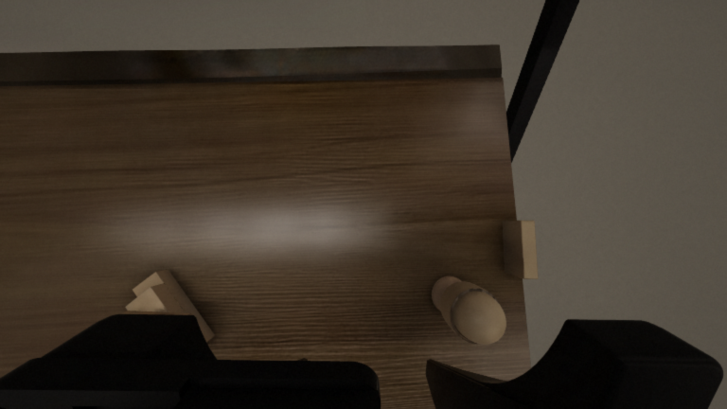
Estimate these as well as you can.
Question: What distance separates the wooden block seen at (525,238) from the wooden egg cup seen at (451,292)? (Unit: inches) Number only.
Answer: 4.0

Question: From where the camera sits, does the wooden egg cup seen at (451,292) lie nearer than point (118,97)? Answer yes or no.
Answer: Yes.

Question: At what distance from the camera does the wooden block seen at (525,238) appear? (Unit: inches) Number only.
Answer: 8.9

Question: distance camera point (531,245)
(Unit: inches) Number only.
Answer: 8.9

Question: Ranking point (473,401) and point (27,244) by distance from the camera, which comes out farther?
Answer: point (27,244)

Question: i need the depth for point (6,168)
(Unit: inches) Number only.
Answer: 9.7

Question: In this picture, how far from the camera is point (127,154)? (Unit: inches) Number only.
Answer: 9.9

Question: please estimate depth for point (192,183)
(Unit: inches) Number only.
Answer: 9.9

